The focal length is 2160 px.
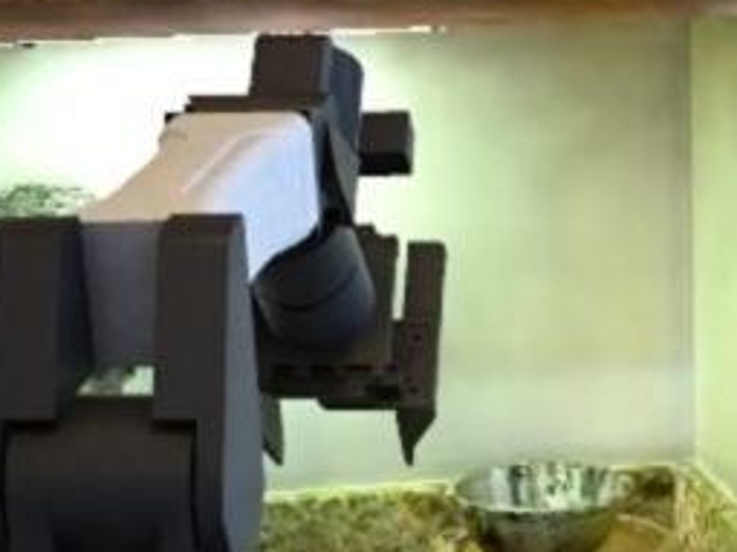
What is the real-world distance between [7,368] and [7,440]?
0.026 metres

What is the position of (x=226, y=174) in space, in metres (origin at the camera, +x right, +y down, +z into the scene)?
(-0.056, -0.040, 0.857)

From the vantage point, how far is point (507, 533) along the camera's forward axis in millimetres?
1535

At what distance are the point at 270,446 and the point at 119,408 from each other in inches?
16.42

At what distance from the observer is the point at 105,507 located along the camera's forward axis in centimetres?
75.1

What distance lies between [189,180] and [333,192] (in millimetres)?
156

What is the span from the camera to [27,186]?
5.362ft

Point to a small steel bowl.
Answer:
[565,521]

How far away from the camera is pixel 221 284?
753mm

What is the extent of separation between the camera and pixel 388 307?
3.685 ft

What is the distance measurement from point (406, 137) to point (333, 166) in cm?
16.5

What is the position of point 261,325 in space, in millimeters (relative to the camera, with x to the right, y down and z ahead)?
(-55, 26, 1130)

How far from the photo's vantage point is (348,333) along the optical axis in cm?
110.8

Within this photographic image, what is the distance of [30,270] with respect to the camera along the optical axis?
2.515ft

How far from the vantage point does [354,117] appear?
1074mm
